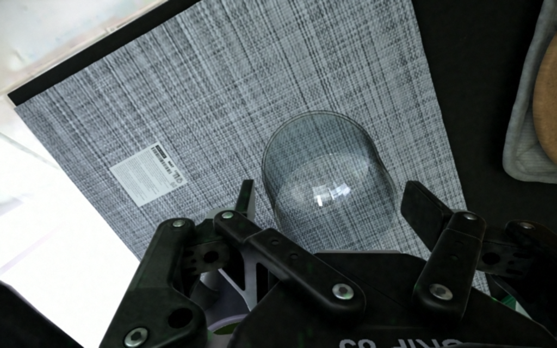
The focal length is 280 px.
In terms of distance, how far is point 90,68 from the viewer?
22.7cm

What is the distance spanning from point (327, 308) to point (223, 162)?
203 millimetres

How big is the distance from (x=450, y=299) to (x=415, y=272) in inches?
0.71

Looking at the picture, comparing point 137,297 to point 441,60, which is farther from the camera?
point 441,60

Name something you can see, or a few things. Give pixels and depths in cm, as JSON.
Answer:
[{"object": "grey pot holder", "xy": [516, 162], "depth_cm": 24.9}]

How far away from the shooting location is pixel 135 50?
0.223 meters

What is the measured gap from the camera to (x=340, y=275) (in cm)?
7.7

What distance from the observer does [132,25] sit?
21.8cm

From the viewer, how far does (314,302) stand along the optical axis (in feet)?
0.236

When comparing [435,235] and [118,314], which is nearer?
[118,314]

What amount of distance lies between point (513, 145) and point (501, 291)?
0.188m

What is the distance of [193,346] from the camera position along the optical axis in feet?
0.219

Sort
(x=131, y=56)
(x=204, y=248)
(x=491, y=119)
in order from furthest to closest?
1. (x=491, y=119)
2. (x=131, y=56)
3. (x=204, y=248)

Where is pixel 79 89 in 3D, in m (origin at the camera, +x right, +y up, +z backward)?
(-0.168, 0.071, -0.233)

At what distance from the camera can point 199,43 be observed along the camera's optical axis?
22.1cm

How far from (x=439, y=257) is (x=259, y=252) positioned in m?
0.055

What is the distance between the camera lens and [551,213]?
0.931 feet

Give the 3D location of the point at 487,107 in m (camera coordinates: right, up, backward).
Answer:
(0.185, 0.059, -0.244)
